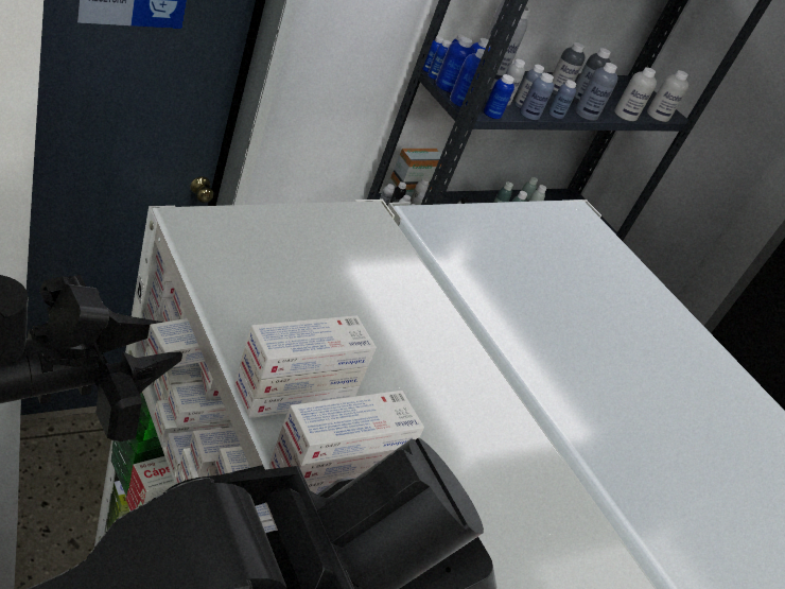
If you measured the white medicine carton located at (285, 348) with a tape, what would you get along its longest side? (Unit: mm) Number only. 112
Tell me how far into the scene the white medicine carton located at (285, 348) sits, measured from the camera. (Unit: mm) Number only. 766
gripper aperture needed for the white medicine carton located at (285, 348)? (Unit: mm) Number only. 50
